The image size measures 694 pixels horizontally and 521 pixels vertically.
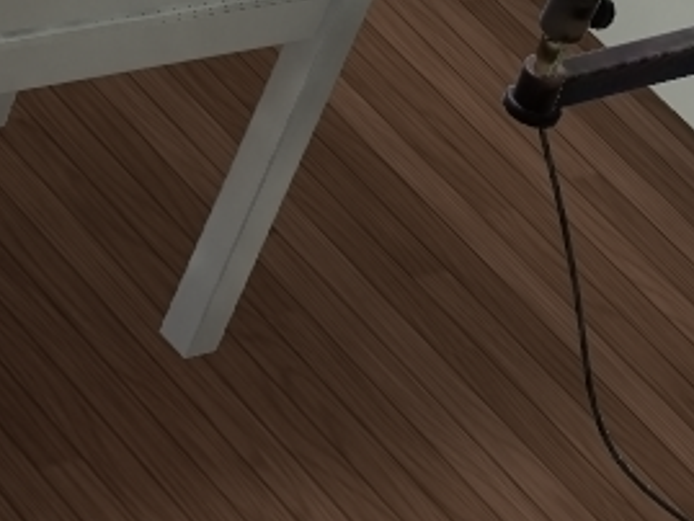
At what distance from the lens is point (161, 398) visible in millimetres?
3675

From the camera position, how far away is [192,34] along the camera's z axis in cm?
338.8

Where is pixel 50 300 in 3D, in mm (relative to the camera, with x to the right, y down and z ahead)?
(-303, 41, 3736)

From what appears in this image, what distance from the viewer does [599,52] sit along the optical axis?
2.143m

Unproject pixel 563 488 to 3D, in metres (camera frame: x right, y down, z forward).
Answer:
(0.225, 0.237, 3.805)

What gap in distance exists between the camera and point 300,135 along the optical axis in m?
3.599

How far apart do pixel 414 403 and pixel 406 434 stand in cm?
5.7

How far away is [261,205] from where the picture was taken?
3.638 m

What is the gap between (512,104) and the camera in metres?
2.112

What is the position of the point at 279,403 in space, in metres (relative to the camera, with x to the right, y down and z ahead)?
(-0.069, 0.146, 3.741)

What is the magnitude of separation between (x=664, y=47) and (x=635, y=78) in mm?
27

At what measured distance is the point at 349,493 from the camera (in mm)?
3665

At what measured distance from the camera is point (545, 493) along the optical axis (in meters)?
3.786

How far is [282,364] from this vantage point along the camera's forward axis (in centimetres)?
379.5
